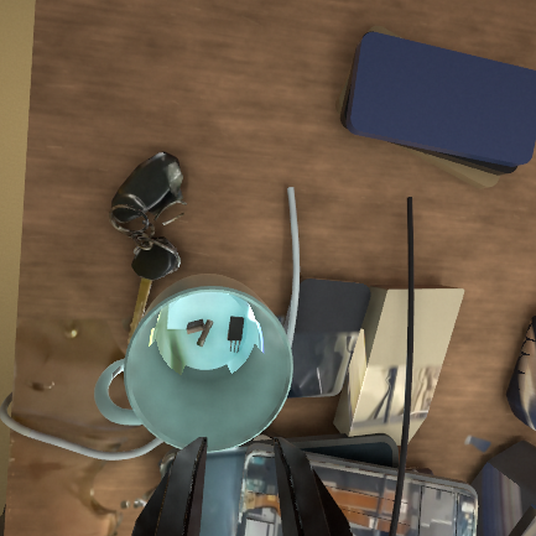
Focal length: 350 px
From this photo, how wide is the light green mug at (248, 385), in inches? 3.3 in
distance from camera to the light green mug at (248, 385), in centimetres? 22.5 cm
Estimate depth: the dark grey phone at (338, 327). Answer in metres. 0.259 m
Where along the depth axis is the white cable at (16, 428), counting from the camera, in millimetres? 240 mm
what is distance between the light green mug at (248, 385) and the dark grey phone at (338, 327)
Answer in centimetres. 8.3 cm
